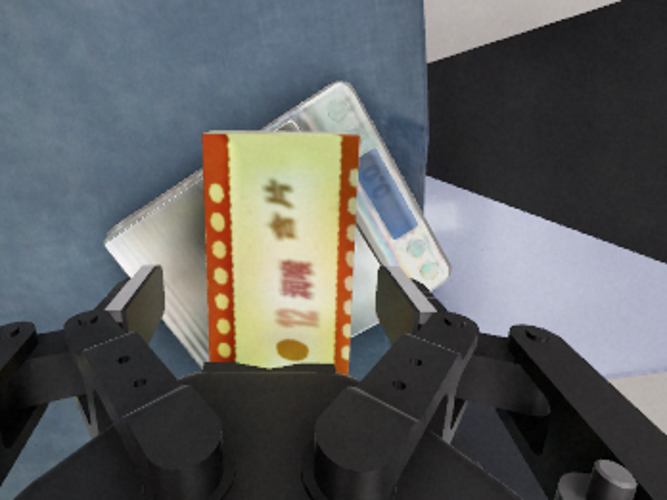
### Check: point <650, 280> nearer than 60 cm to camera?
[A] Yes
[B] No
[B] No

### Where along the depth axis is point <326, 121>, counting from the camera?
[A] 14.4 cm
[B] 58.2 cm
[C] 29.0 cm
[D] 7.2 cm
[A] 14.4 cm

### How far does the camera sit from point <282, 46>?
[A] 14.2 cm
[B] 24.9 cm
[A] 14.2 cm

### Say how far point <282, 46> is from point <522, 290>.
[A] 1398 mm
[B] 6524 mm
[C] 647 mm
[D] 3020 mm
[C] 647 mm

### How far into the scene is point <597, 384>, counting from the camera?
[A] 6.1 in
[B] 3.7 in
[B] 3.7 in

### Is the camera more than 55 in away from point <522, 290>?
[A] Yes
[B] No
[B] No

